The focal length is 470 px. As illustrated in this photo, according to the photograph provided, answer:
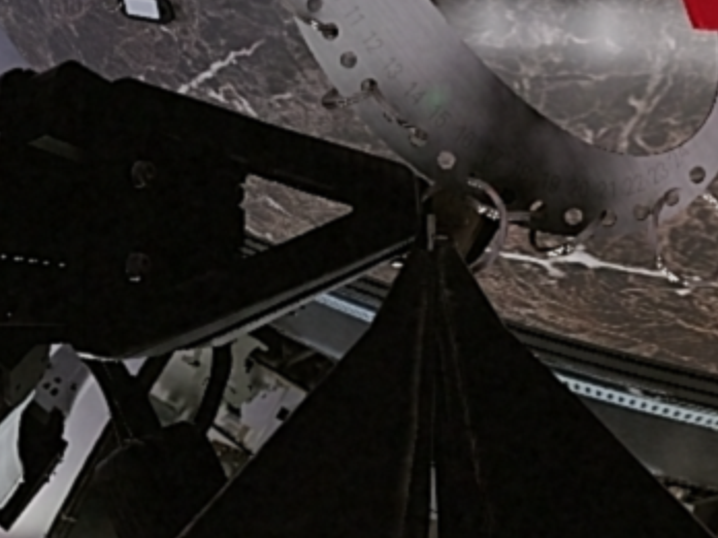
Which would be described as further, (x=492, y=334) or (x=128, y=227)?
(x=128, y=227)

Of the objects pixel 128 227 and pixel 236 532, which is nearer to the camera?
pixel 236 532

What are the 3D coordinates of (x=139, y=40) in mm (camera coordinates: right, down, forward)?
(-158, -150, 274)

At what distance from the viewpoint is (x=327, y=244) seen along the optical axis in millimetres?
100

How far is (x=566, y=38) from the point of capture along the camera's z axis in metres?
0.12

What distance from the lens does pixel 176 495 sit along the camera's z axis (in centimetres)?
10.9

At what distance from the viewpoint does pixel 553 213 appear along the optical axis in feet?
0.32

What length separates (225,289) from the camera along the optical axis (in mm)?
99

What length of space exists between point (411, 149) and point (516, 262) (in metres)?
0.18

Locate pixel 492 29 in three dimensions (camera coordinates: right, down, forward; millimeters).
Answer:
(43, -80, 138)

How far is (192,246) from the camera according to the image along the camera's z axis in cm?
12.7

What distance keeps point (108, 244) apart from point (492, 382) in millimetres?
86

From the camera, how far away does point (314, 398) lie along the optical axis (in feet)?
0.17

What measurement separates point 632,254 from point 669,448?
0.41m

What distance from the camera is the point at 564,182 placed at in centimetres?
9.3

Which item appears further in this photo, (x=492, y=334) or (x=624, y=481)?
(x=492, y=334)

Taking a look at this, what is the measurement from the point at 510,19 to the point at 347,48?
0.07 metres
